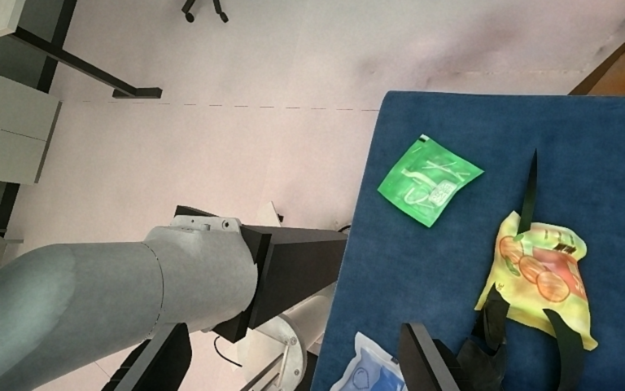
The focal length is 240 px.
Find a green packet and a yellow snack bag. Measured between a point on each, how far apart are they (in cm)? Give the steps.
Green packet: at (426, 198), depth ≈ 29.6 cm
Yellow snack bag: at (529, 283), depth ≈ 23.4 cm
Gap across the image ≈ 11.0 cm
Depth gap = 29.6 - 23.4 = 6.2 cm
Total distance = √(gap across the image² + depth gap²) = √(11.0² + 6.2²) = 12.6 cm
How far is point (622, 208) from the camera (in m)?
0.236
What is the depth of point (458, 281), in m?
0.280
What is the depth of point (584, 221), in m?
0.245
